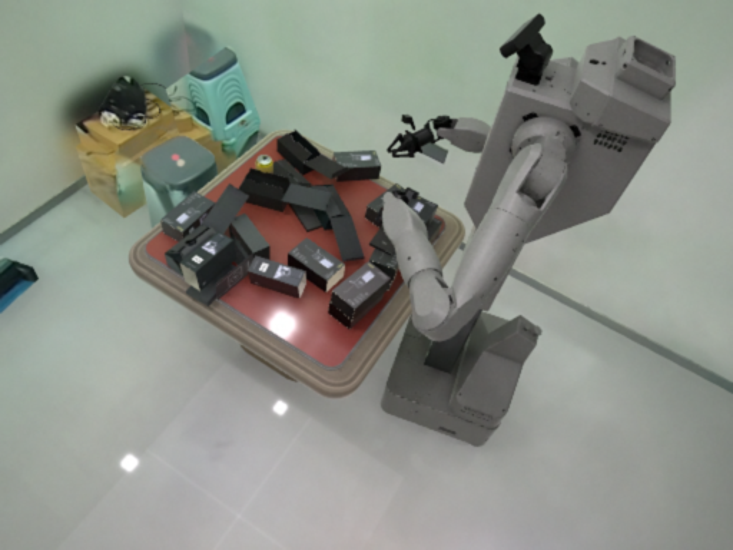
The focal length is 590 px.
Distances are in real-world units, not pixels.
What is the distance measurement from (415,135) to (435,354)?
0.92m

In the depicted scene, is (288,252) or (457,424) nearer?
(288,252)

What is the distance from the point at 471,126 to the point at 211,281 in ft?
3.45

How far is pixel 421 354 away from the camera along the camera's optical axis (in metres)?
2.59

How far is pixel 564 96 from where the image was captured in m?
1.44

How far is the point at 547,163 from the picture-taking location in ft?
4.55

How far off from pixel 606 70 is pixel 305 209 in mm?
1196

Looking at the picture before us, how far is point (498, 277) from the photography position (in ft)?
4.53

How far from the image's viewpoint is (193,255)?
192.4 centimetres

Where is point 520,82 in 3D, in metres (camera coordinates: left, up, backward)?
(-0.382, 0.478, -1.456)

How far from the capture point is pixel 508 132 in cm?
153.0

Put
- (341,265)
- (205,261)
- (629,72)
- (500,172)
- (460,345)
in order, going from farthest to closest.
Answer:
(460,345), (341,265), (205,261), (500,172), (629,72)

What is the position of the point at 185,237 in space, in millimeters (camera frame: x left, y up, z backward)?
(626, 131, -2029)

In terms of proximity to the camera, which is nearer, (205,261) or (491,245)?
(491,245)

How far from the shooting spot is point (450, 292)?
1406mm

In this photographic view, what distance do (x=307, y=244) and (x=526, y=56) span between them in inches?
38.33

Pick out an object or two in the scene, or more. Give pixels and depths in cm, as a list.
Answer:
- open black box [279, 195]: 217.0 cm
- long black box [348, 248]: 212.9 cm
- plain black box [255, 242]: 201.7 cm
- printed black box [328, 269]: 201.5 cm

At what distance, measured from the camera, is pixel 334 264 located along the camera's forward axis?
6.670ft
